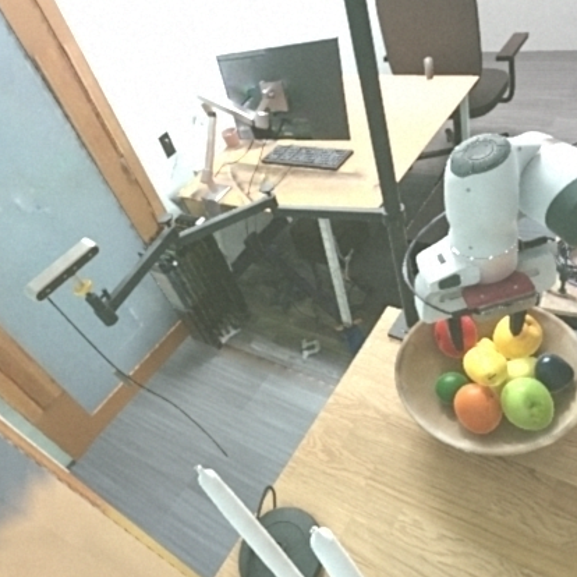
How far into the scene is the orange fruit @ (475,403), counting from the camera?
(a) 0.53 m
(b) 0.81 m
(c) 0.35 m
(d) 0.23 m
b
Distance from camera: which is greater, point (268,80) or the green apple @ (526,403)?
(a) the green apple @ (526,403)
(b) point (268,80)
b
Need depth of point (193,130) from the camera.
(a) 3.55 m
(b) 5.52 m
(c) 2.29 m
c
